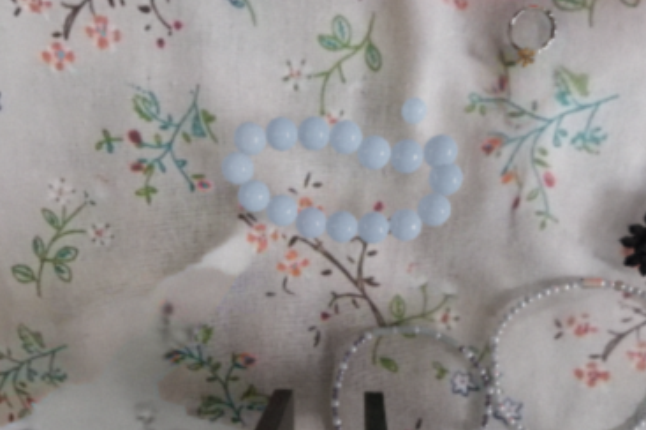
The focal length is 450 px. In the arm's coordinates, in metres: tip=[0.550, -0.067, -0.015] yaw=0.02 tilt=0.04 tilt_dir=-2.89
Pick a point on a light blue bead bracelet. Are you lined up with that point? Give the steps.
Light blue bead bracelet: pixel (250, 196)
Going straight down, the gripper lands at: (332, 404)
Gap right in the image: about -0.027 m
Gap up in the image: about 0.078 m
Image right, in the arm's axes = (cos(yaw), sin(yaw)) = (cos(0.02), sin(0.02)) = (1.000, 0.020)
Image up, in the arm's axes = (-sin(yaw), cos(yaw)) = (-0.020, 1.000)
Move = gap right * image right + gap up * image up = -0.027 * (1.000, 0.020) + 0.078 * (-0.020, 1.000) = (-0.029, 0.077) m
New position = tip + move = (0.550, -0.067) + (-0.029, 0.077) = (0.521, 0.010) m
Length of the move = sqrt((-0.029)^2 + 0.077^2) = 0.082 m
Lined up (within 0.02 m)? 0.082 >= 0.02, so no
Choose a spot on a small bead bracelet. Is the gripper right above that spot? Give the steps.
Small bead bracelet: pixel (581, 284)
Going straight down, the gripper lands at: (332, 404)
Gap right in the image: about 0.085 m
Gap up in the image: about 0.047 m
Image right, in the arm's axes = (cos(yaw), sin(yaw)) = (cos(0.02), sin(0.02)) = (1.000, 0.020)
Image up, in the arm's axes = (-sin(yaw), cos(yaw)) = (-0.020, 1.000)
Move = gap right * image right + gap up * image up = 0.085 * (1.000, 0.020) + 0.047 * (-0.020, 1.000) = (0.084, 0.049) m
New position = tip + move = (0.550, -0.067) + (0.084, 0.049) = (0.634, -0.018) m
Length of the move = sqrt(0.084^2 + 0.049^2) = 0.097 m
Lined up (within 0.02 m)? 0.097 >= 0.02, so no
